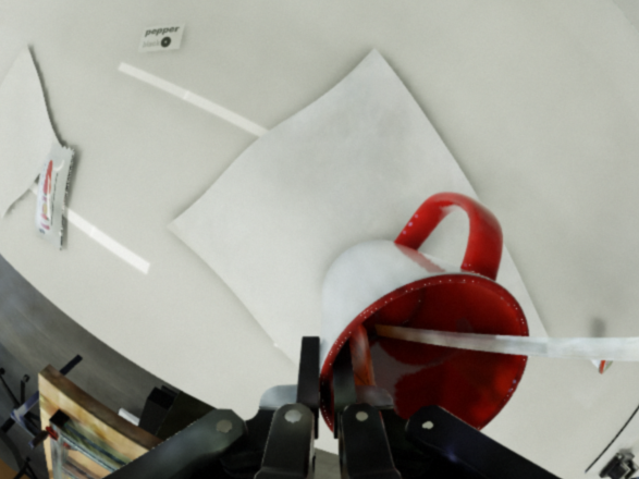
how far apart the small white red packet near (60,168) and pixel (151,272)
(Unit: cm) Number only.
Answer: 12.1
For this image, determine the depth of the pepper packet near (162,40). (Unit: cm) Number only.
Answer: 17.5
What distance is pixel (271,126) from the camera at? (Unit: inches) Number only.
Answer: 7.6
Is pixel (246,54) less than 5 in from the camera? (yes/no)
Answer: No
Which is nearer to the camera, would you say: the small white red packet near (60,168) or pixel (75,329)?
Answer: small white red packet near (60,168)
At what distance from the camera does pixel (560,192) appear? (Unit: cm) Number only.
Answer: 20.5
